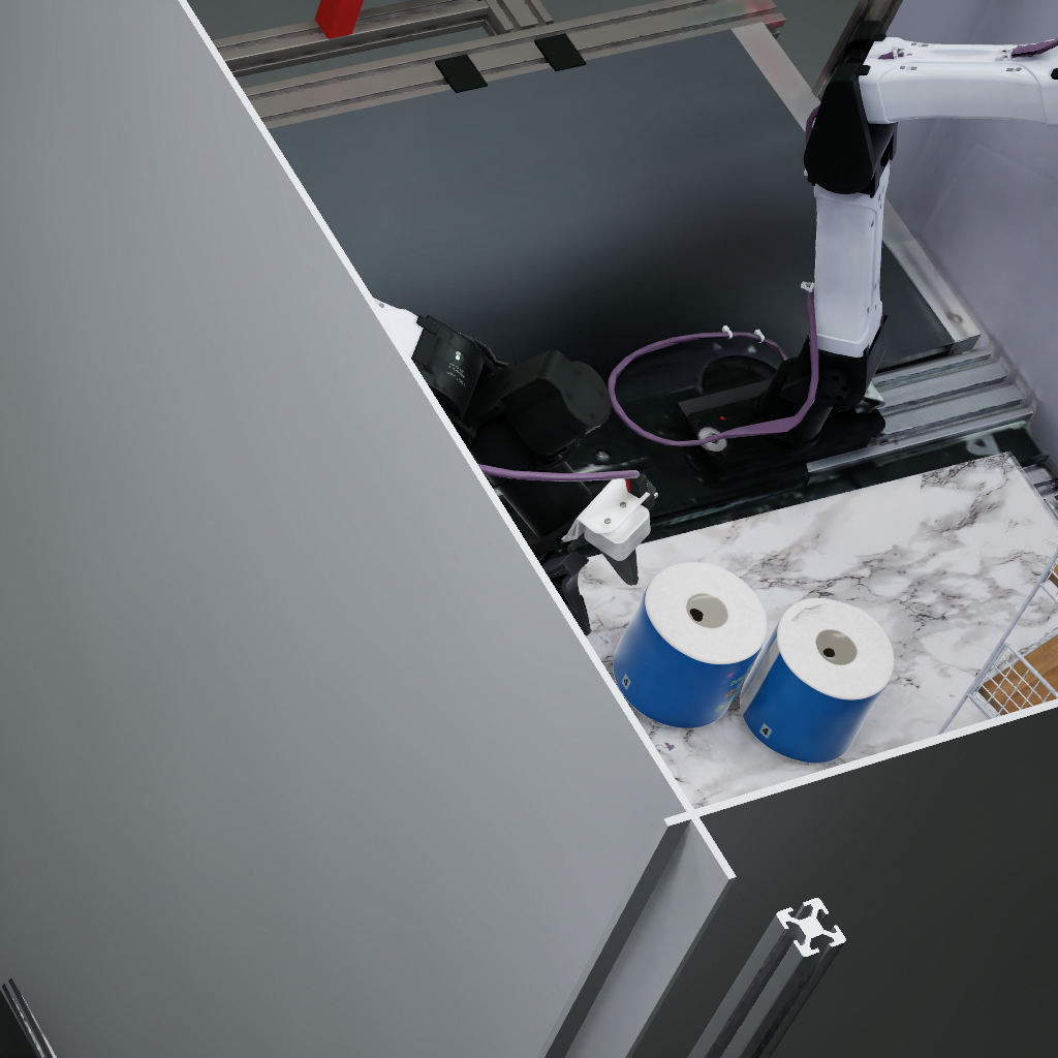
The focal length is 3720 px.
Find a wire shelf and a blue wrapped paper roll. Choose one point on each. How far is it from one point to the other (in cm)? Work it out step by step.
Wire shelf: pixel (1038, 675), depth ≈ 301.4 cm
Blue wrapped paper roll: pixel (685, 658), depth ≈ 321.9 cm
Offset across the image ≈ 27.8 cm
Depth offset = 321.9 - 301.4 = 20.5 cm
Straight-line distance = √(offset across the image² + depth offset²) = √(27.8² + 20.5²) = 34.5 cm
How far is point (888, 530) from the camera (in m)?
3.516
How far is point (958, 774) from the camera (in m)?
2.186
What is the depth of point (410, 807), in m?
2.332
